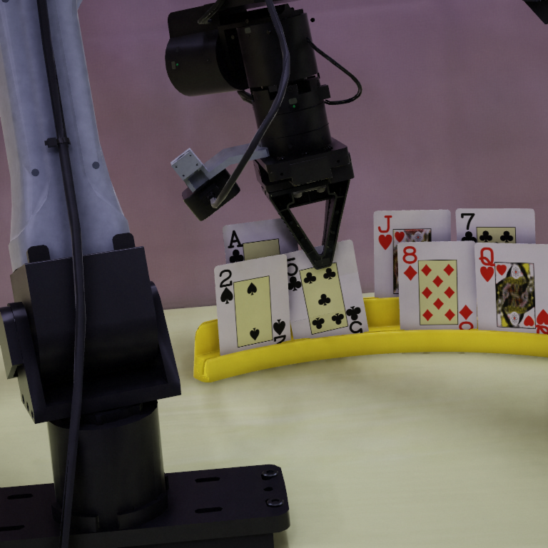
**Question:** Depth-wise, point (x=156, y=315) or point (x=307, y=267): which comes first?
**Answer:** The closer one is point (x=156, y=315).

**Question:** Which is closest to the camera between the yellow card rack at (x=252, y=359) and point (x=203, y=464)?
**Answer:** It looks like point (x=203, y=464) is nearer.

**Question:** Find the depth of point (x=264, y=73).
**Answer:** About 880 mm.

